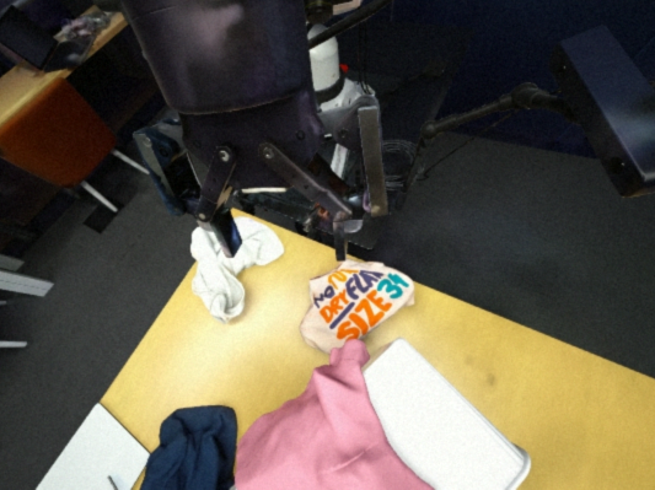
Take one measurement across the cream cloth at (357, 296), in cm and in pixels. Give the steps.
Physical span ≈ 26.4 cm
Endpoints: (300, 329), (400, 272)
Span in the image = √((400 - 300)² + (329 - 272)²) = 115 px
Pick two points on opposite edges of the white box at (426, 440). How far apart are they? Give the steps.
Physical span ≈ 9.6 cm
Endpoints: (405, 463), (465, 399)
Span in the image = √((465 - 405)² + (463 - 399)²) = 88 px
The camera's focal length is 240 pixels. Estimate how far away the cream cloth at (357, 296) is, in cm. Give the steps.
Depth = focal length × physical span / span in the image = 240 × 26.4 / 115 = 55.1 cm
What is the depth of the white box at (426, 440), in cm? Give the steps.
Depth = focal length × physical span / span in the image = 240 × 9.6 / 88 = 26.2 cm
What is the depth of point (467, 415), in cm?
26.7
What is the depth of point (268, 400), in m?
0.55
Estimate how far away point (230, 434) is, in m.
0.53
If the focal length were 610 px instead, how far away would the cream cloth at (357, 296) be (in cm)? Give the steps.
Depth = focal length × physical span / span in the image = 610 × 26.4 / 115 = 140.0 cm
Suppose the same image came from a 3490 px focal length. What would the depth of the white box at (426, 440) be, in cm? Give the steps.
Depth = focal length × physical span / span in the image = 3490 × 9.6 / 88 = 380.7 cm
